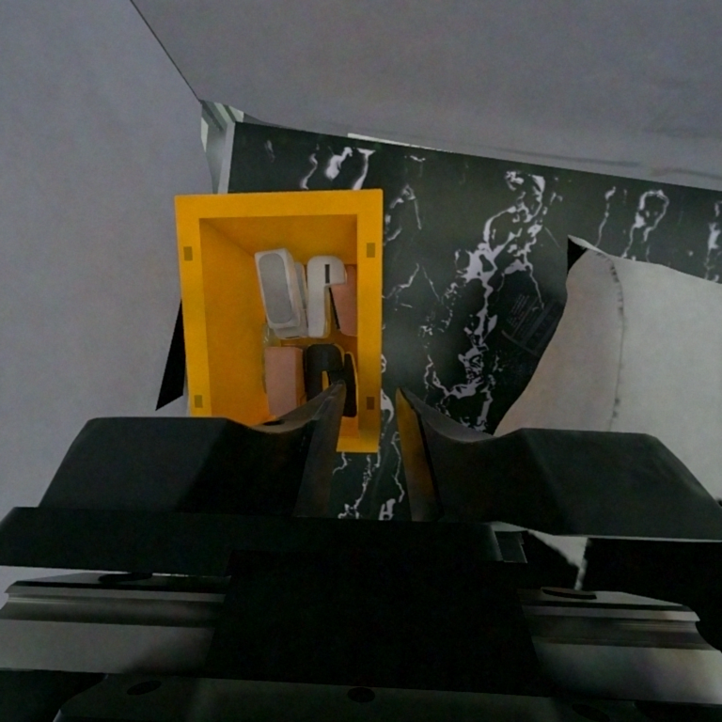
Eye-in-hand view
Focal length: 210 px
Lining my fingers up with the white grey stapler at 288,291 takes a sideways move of 6.2 centimeters to the left.
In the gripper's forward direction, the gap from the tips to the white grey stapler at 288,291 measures 5.8 centimeters.
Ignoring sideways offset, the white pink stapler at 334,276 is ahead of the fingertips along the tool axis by 8.2 centimeters.
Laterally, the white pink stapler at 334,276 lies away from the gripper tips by 3.1 centimeters to the left.
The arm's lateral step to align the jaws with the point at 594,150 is 19.2 centimeters to the right.
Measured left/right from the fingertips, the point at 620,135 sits 19.8 centimeters to the right.
